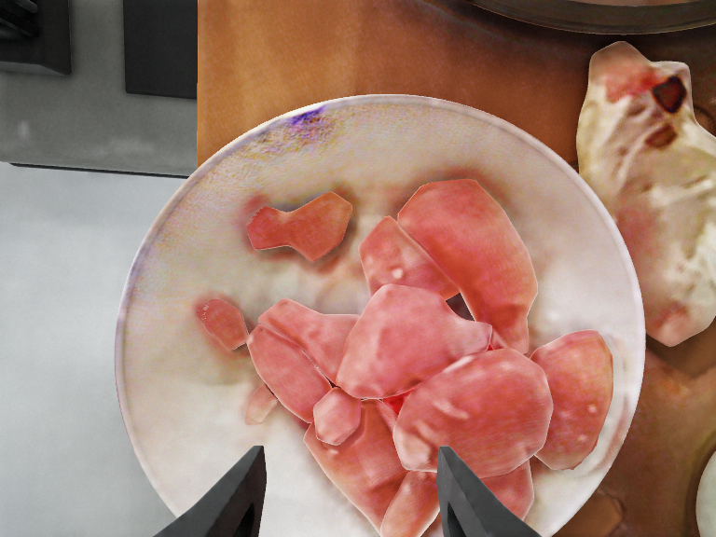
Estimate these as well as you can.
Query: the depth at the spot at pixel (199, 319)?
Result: 17.6 centimeters
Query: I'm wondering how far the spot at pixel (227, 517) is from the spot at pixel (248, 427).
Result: 10.2 centimeters
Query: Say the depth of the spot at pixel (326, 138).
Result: 15.5 centimeters
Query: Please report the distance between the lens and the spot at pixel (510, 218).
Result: 17.6 centimeters
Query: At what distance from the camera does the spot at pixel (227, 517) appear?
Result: 9.2 centimeters
